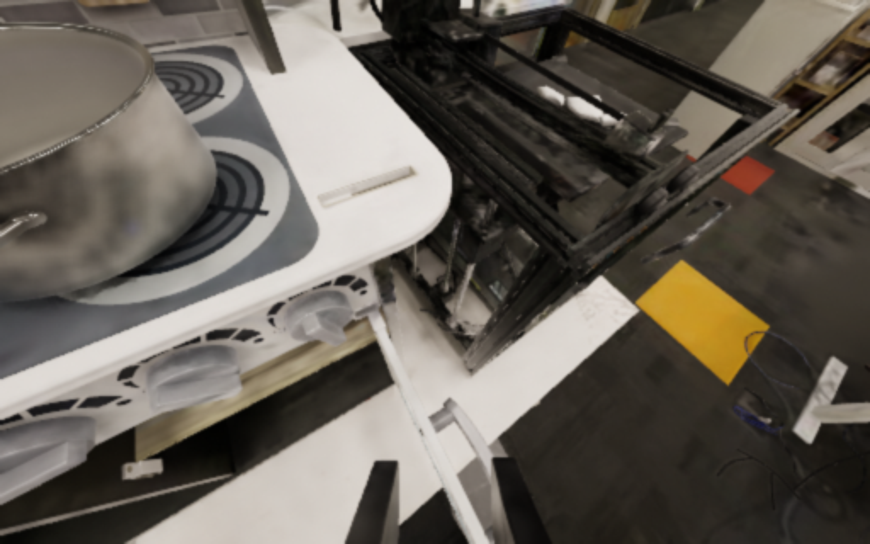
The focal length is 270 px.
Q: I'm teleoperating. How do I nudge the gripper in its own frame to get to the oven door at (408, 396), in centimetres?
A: You'd move 2.2 cm left, 1.3 cm down and 11.8 cm forward.
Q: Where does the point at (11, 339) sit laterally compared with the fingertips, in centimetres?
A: Best guess: 16.8 cm left.
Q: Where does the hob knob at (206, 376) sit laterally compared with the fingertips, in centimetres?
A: Best guess: 13.0 cm left.
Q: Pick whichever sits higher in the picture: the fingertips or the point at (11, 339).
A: The point at (11, 339) is higher in the picture.
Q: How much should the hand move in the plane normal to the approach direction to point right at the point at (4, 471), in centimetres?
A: The in-plane displacement from the gripper axis to the point at (4, 471) amounts to 20.1 cm left and 2.1 cm down.
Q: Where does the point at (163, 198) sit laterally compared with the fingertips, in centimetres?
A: Best guess: 11.6 cm left.
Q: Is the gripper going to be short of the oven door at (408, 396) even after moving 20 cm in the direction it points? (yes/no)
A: No.
